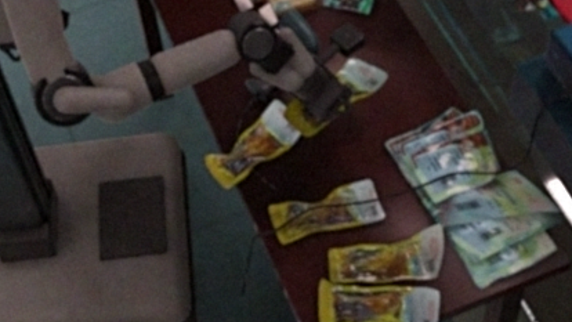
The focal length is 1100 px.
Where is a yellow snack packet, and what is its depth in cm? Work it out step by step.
Pixel: (398, 257)
Opposite edges: (330, 275), (443, 249)
Span in pixels = √((443 - 330)² + (275 - 249)²) = 116 px
Physical span ≈ 17.8 cm
Distance = focal length × physical span / span in pixels = 1100 × 17.8 / 116 = 168.8 cm
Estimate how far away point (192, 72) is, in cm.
157.2
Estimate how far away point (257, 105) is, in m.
1.90
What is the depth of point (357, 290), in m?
1.65
